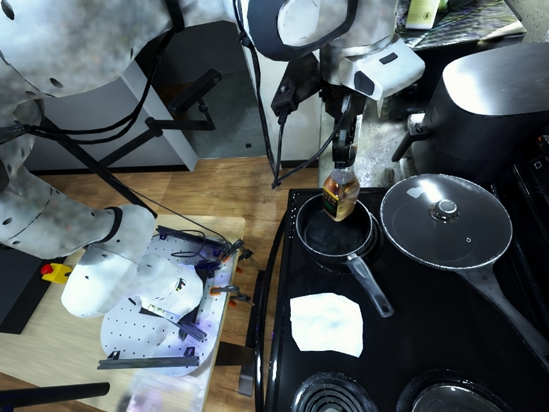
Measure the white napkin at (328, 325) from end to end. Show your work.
Real size: about 16.8 cm
Edge pixels: (291, 325), (362, 325)
Size in the image = 362 - 291 = 71 px
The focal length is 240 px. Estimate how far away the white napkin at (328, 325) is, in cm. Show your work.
Depth = focal length * real size / size in the image = 240 * 16.8 / 71 = 56.8 cm
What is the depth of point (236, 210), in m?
2.014
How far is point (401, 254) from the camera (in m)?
0.644
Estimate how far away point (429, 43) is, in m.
0.730
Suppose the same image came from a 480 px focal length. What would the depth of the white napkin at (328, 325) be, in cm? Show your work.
Depth = focal length * real size / size in the image = 480 * 16.8 / 71 = 113.6 cm
